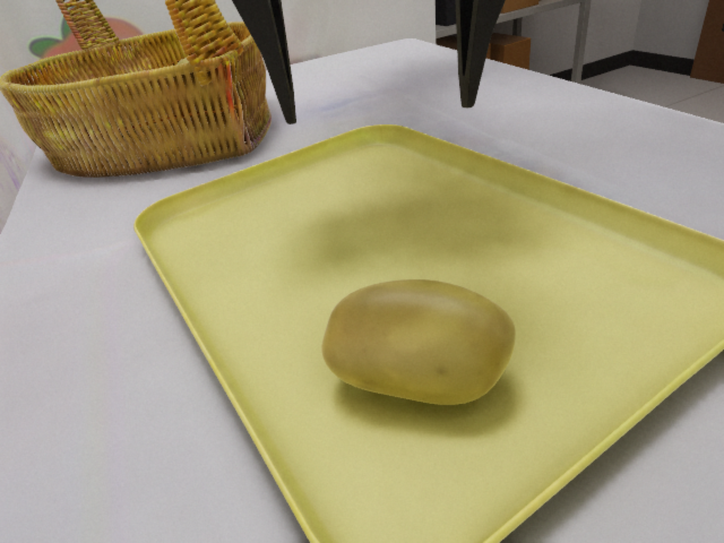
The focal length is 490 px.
> Tell me which of the yellow wicker handbasket @ 231,104 and pixel 161,381 sits nearer to the lens.
Closer: pixel 161,381
> Determine whether pixel 60,227 or pixel 639,389 is closer to the camera.
It looks like pixel 639,389 is nearer.
> Range to pixel 149,137 (mm)?
Around 404 millimetres.
> quick q: pixel 655,368 under 400 millimetres from the cam?
Yes
> Work out how far pixel 258,502 is from the camera's viewpoint. [mm]
Estimated at 167 millimetres.
> Under 400 millimetres from the camera, pixel 520,458?
Yes
> I'm wondering how far pixel 520,458 is from the yellow wicker handbasket @ 231,104. [mm]
My estimate is 347 millimetres.
